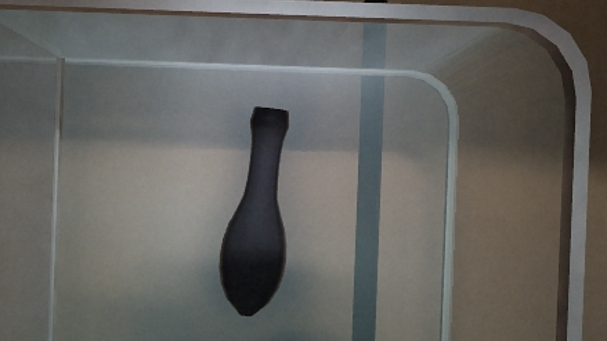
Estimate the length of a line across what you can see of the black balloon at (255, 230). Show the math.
True span ~ 4.8 cm
Edge pixels: (247, 316), (268, 107)
Span in the image = sqrt((268 - 247)**2 + (316 - 107)**2) = 210 px
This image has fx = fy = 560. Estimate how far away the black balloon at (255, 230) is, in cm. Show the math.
Depth = focal length * true span / span in the image = 560 * 4.8 / 210 = 12.8 cm
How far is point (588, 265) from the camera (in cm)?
13.8
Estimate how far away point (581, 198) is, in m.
0.084
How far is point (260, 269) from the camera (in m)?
0.127
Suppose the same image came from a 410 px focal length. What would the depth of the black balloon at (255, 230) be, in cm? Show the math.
Depth = focal length * true span / span in the image = 410 * 4.8 / 210 = 9.4 cm
